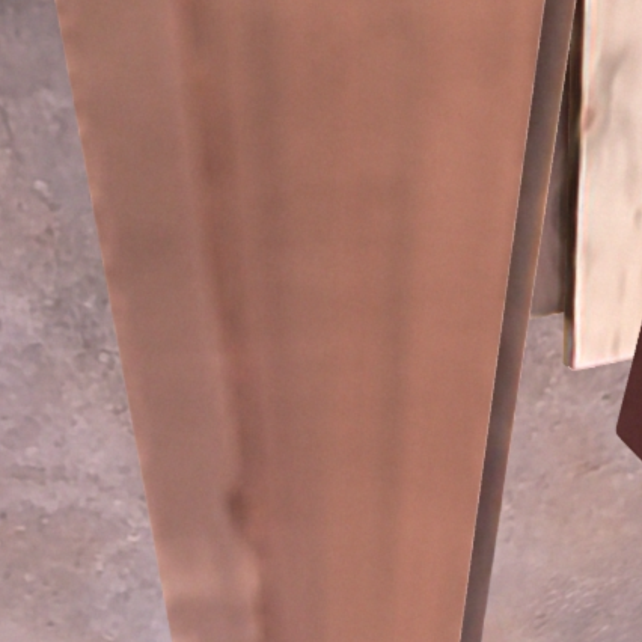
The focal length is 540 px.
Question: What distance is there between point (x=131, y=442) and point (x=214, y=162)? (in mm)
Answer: Straight line: 964 mm.

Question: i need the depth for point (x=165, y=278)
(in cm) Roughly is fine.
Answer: Close to 9 cm.

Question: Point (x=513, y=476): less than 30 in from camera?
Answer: no

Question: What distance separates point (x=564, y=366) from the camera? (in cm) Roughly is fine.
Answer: Around 103 cm.

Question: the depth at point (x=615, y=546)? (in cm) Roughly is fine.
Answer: Maybe 123 cm.

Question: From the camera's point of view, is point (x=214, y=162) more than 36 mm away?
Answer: yes

